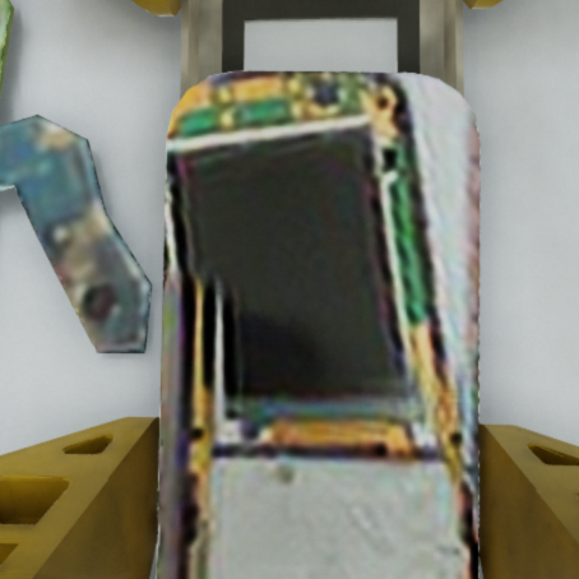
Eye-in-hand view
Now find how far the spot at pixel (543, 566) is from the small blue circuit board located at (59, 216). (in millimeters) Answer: About 91 millimetres
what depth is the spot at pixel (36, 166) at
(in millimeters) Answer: About 106 millimetres
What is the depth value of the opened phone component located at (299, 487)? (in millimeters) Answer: About 91 millimetres
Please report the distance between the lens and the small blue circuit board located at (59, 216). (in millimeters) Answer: About 106 millimetres
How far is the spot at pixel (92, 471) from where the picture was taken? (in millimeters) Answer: About 73 millimetres
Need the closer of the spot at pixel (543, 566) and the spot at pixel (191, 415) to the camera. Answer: The spot at pixel (543, 566)
